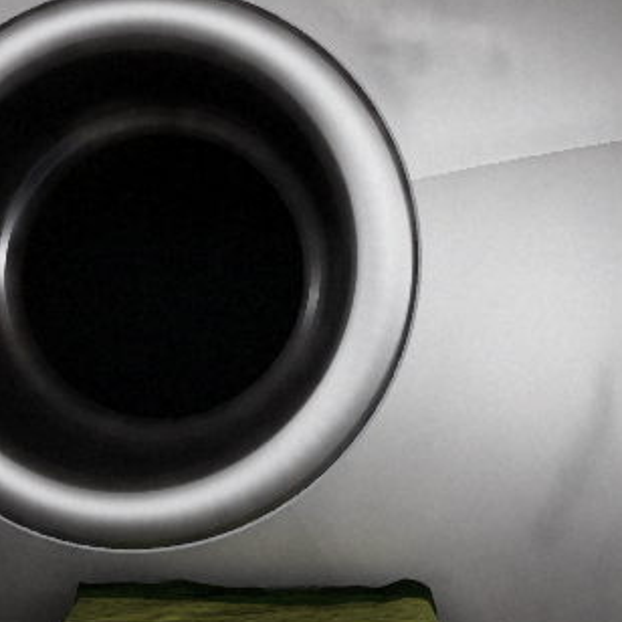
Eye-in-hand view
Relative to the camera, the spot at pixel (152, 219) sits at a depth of 25.2cm.
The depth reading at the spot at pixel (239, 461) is 12.4cm.
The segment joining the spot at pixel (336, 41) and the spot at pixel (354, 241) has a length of 4.0cm.
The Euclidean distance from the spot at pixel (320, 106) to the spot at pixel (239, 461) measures 7.0cm.
